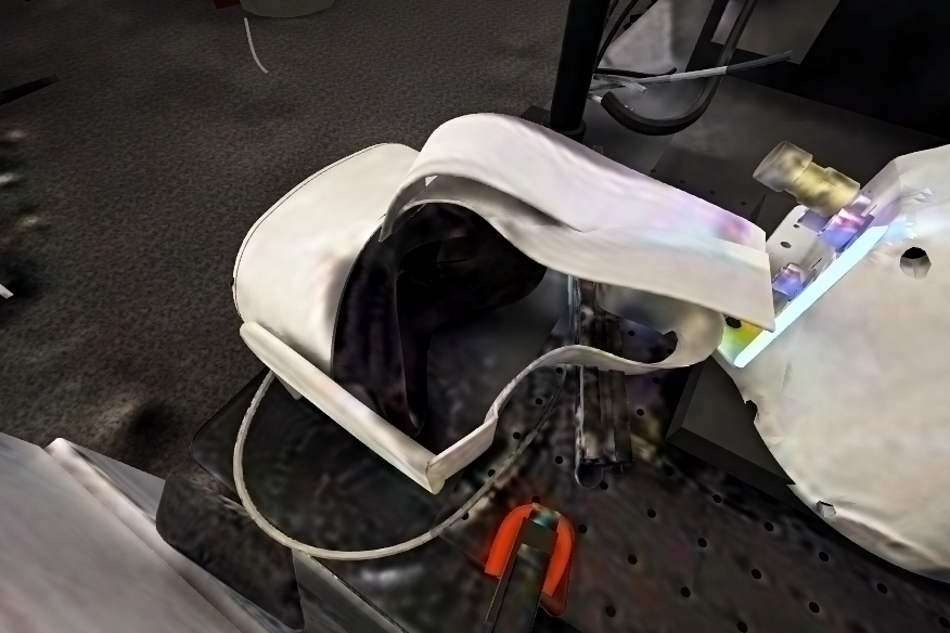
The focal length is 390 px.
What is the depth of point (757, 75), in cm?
42.0
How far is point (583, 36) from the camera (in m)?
0.305
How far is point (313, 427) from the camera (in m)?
0.227
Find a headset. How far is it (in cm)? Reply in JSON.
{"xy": [337, 282], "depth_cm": 17.6}
